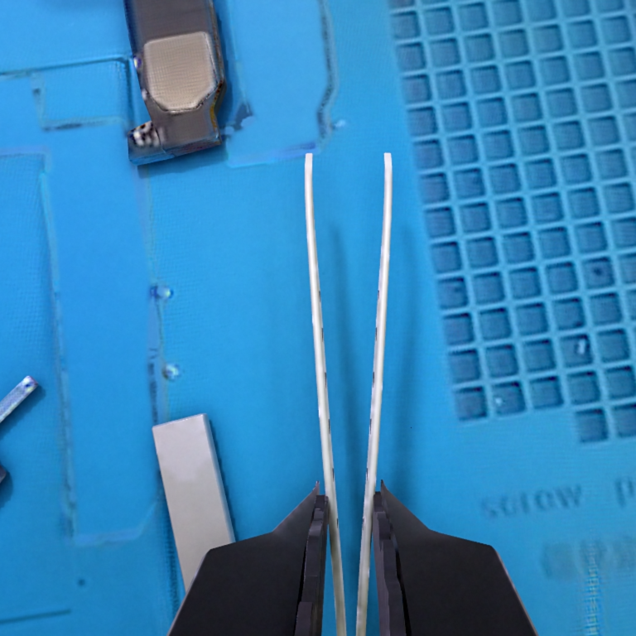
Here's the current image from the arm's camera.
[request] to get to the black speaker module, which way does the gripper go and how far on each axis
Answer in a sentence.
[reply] Using the gripper's own axes, the move from the fingertips to the black speaker module is 3.5 cm left, 8.4 cm up and 3.3 cm forward.
